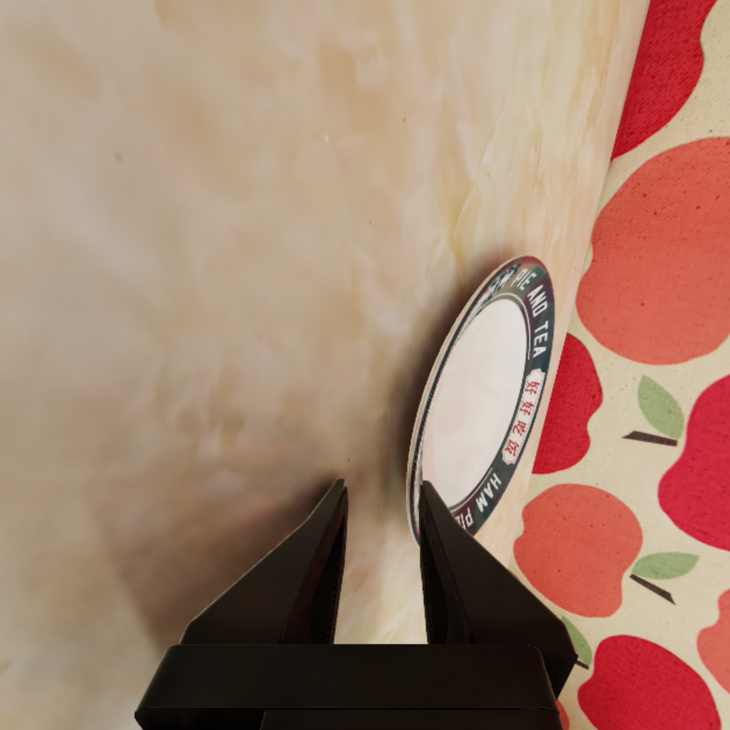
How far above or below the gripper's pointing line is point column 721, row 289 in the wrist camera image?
On the wrist cam picture, point column 721, row 289 is away from where the fingers aim, vertically, by 3.2 centimetres up.
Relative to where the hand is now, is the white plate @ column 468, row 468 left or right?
Relative to my fingers, the white plate @ column 468, row 468 is on my right.
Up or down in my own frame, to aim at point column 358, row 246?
To be aimed dead at point column 358, row 246, I should move in my camera view up.
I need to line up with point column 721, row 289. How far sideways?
The lateral offset of point column 721, row 289 from the gripper fingertips is 28.2 centimetres to the right.
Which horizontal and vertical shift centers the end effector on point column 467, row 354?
The in-plane displacement between the gripper axis and point column 467, row 354 amounts to 4.3 centimetres to the right and 3.0 centimetres up.
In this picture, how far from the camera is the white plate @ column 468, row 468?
The image puts the white plate @ column 468, row 468 at a depth of 24.5 centimetres.
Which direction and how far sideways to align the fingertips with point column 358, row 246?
Measured left/right from the fingertips, point column 358, row 246 sits 0.7 centimetres to the left.
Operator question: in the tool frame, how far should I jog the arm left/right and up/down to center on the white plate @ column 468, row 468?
To line the gripper up with the white plate @ column 468, row 468 in its own frame, it should move 5.4 centimetres to the right and 5.6 centimetres down.
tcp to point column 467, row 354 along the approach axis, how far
In the pointing direction, the distance still to close between the jaws and point column 467, row 354 is 6.9 centimetres.
